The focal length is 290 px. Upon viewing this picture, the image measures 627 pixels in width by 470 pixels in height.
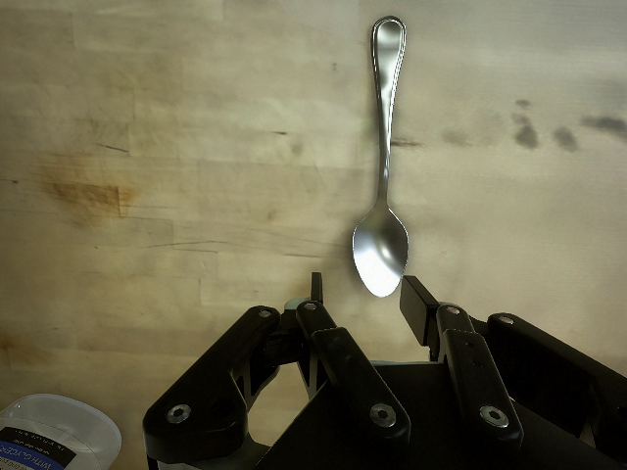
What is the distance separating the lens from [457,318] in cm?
11.4

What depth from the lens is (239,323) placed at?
106mm

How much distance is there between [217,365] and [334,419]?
36 millimetres

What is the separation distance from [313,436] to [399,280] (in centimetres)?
15.8

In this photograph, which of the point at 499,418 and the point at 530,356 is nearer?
the point at 499,418

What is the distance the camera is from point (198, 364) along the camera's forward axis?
3.34 inches

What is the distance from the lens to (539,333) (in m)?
0.106

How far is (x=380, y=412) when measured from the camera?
66mm

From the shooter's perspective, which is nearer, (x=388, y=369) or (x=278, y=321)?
(x=388, y=369)

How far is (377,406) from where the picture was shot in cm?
6.8

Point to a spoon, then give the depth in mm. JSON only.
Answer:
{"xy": [390, 254], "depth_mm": 219}

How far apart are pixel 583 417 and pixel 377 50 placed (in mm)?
218

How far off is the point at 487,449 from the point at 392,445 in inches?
0.84

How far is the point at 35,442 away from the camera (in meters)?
0.213

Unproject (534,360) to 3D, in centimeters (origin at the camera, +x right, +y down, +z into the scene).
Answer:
(8.2, 4.7, 10.9)

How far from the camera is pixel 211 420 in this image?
0.068 meters

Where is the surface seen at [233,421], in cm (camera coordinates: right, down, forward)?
(-1.9, 4.4, 6.8)

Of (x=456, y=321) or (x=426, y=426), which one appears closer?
(x=426, y=426)
